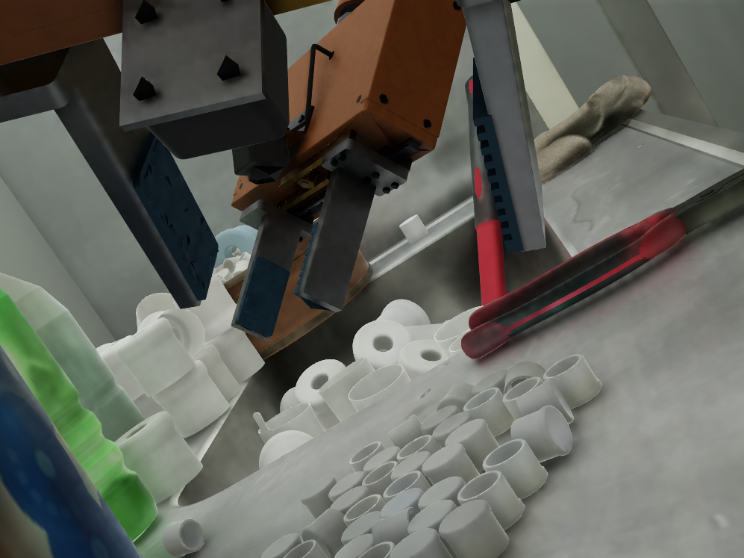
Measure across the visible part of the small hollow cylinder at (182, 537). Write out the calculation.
True size ≈ 2.5 cm
Edges: (162, 542), (204, 533)
Apparent size = √((204 − 162)² + (542 − 533)²) = 43 px
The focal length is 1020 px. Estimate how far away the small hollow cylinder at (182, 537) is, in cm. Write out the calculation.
Distance from the camera = focal length × true size ÷ apparent size = 1020 × 2.5 ÷ 43 = 59.3 cm
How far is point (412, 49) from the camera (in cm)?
51.1
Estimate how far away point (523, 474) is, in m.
0.390
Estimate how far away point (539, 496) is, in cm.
38.6
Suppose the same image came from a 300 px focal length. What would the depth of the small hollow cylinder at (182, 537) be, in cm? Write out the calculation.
Distance from the camera = focal length × true size ÷ apparent size = 300 × 2.5 ÷ 43 = 17.4 cm
